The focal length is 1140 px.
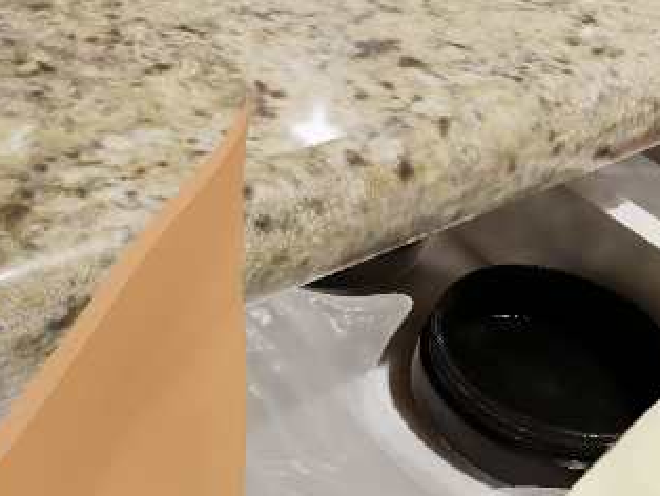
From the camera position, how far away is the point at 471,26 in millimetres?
367

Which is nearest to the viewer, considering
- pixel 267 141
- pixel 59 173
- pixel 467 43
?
pixel 59 173

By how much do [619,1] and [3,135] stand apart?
0.24m

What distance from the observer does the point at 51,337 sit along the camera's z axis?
0.786 ft

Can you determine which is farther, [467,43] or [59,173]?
[467,43]

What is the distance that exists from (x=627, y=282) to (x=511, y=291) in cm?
4.3

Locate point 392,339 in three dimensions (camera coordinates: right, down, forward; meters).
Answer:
(0.023, 0.034, 0.428)

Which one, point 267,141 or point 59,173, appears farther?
point 267,141

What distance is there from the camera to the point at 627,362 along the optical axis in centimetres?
43.3

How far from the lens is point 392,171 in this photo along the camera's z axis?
0.30m

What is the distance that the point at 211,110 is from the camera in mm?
294

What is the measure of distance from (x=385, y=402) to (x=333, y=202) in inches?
5.30

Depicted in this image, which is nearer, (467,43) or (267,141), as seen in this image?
(267,141)

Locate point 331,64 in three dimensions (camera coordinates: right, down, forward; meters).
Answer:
(0.000, -0.053, 0.327)

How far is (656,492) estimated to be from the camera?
12.77 inches

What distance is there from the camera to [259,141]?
285 mm

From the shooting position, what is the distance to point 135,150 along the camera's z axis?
27.2cm

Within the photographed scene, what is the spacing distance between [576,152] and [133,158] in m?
0.15

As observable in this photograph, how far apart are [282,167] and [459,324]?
0.17 m

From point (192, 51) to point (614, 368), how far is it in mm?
210

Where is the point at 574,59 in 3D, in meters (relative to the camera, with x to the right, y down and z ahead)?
(0.078, -0.060, 0.359)

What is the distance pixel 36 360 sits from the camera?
9.47 inches

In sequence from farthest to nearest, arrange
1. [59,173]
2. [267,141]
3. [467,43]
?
[467,43], [267,141], [59,173]
